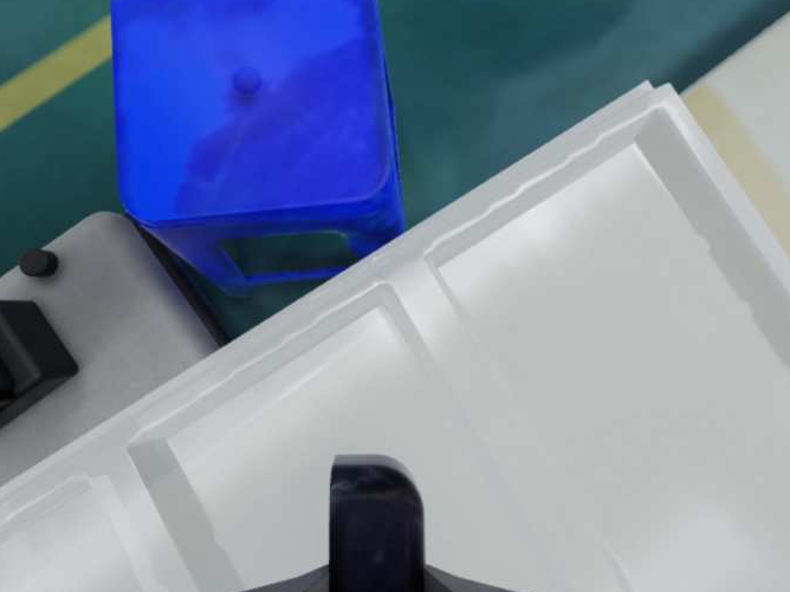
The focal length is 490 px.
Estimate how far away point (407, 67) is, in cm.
97.1
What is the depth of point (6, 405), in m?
0.62
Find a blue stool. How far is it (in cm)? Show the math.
Position in the image: (269, 95)
Edges: (116, 138), (394, 112)
Size in the image = √((394 - 116)² + (138 - 112)²) = 279 px
Actual size ≈ 26.3 cm
Distance = focal length × actual size / size in the image = 490 × 26.3 / 279 = 46.2 cm
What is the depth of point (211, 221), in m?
0.47
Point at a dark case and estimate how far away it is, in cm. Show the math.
Position in the image: (389, 554)
Edges: (329, 536), (425, 536)
Size in the image = 425 - 329 = 96 px
Actual size ≈ 3.0 cm
Distance = focal length × actual size / size in the image = 490 × 3.0 / 96 = 15.3 cm
